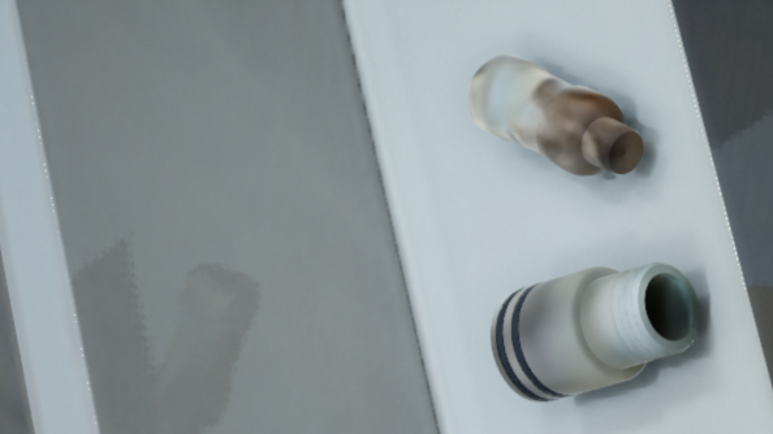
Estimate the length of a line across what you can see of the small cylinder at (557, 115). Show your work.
Actual size ≈ 1.7 cm
Opposite edges: (539, 153), (573, 85)
Size in pixels = sqrt((573 - 539)^2 + (153 - 85)^2) = 76 px
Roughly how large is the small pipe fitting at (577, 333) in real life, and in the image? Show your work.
Actual size ≈ 4.8 cm
Opposite edges: (493, 357), (697, 299)
Size in pixels = sqrt((697 - 493)^2 + (357 - 299)^2) = 212 px
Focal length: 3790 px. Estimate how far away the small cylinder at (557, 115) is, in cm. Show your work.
Depth = focal length * actual size / size in pixels = 3790 * 1.7 / 76 = 84.8 cm
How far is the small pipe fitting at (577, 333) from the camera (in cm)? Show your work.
Depth = focal length * actual size / size in pixels = 3790 * 4.8 / 212 = 85.8 cm
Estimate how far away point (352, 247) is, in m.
0.892
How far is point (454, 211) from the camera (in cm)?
88.9
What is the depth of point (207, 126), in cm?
87.7
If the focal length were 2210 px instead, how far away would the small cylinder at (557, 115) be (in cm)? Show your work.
Depth = focal length * actual size / size in pixels = 2210 * 1.7 / 76 = 49.4 cm
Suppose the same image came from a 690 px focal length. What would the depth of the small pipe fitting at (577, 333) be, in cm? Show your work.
Depth = focal length * actual size / size in pixels = 690 * 4.8 / 212 = 15.6 cm
